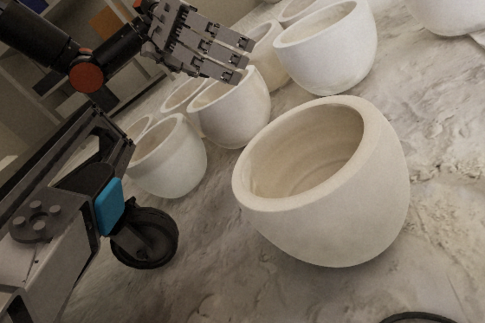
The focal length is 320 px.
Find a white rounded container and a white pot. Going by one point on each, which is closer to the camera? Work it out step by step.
White rounded container: at (339, 164), depth ≈ 52.4 cm
White pot: at (319, 61), depth ≈ 68.9 cm
Compare the depths: 52.4 < 68.9
Closer to the camera: white rounded container
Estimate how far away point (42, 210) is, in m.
0.118
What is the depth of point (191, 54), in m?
0.586
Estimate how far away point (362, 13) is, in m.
0.665
